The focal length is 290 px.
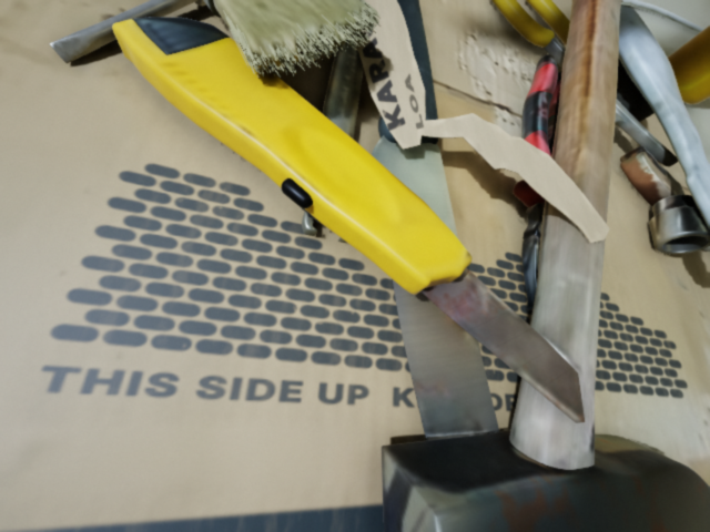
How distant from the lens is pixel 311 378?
107 millimetres

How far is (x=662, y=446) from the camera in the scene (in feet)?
0.505

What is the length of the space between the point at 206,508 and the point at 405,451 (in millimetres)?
62

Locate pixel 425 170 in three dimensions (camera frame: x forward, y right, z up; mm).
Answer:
(146, 35, 48)

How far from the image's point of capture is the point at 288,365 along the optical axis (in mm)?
106

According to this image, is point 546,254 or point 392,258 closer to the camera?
point 392,258

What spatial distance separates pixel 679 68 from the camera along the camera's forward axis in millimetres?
319

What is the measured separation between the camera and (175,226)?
0.353 feet

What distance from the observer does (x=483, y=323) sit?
0.352ft

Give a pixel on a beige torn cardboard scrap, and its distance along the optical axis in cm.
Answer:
[510, 154], 13.8 cm

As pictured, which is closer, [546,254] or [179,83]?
[179,83]

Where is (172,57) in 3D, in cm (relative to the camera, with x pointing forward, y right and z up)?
(10.9, -6.8, 7.8)

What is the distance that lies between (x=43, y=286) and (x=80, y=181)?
0.124ft

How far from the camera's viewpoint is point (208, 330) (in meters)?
0.101

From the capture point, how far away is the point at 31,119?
103mm

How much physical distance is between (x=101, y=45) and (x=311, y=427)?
0.551ft

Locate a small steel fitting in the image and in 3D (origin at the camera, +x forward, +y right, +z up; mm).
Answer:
(688,224), at (187, 213, 27)

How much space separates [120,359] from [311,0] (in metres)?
0.146

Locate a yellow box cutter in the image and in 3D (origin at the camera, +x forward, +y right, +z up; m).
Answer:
(318, 171), at (0.105, -0.013, 0.034)

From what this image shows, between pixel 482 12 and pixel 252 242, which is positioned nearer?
pixel 252 242
